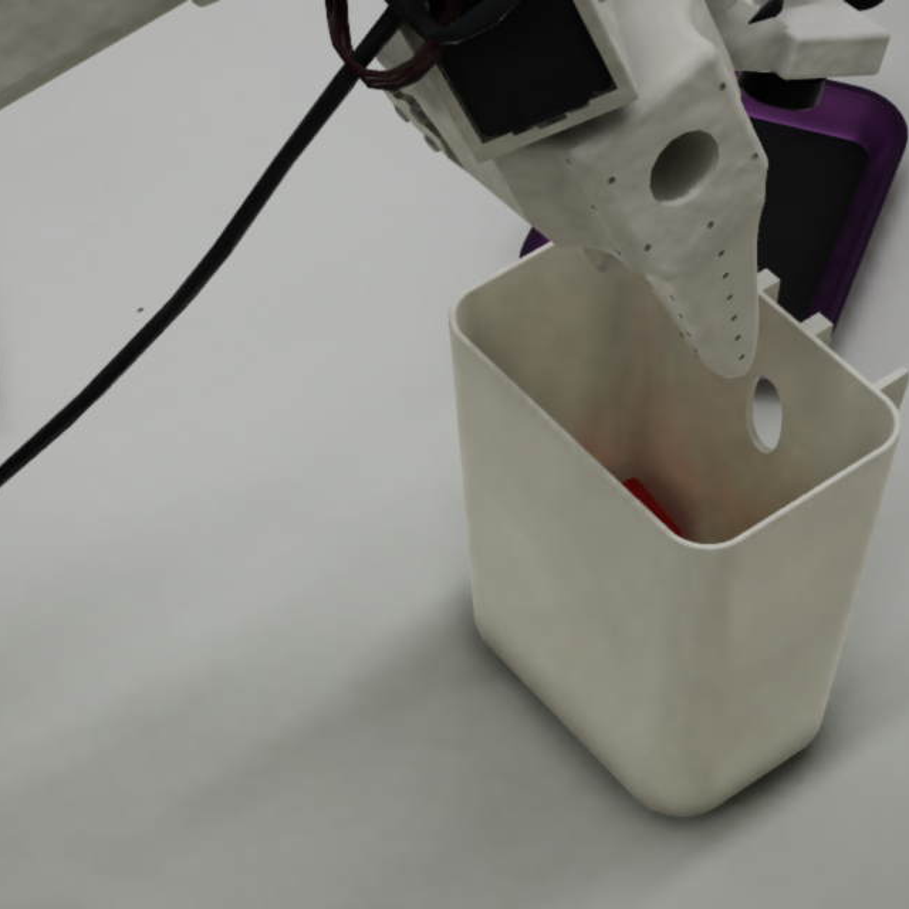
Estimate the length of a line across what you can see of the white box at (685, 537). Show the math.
True size: about 9.4 cm
Edges: (464, 510), (864, 560)
Apparent size = sqrt((864 - 464)^2 + (560 - 510)^2) = 403 px
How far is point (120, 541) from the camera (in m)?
0.704
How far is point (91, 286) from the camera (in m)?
0.763
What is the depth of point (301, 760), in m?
0.657
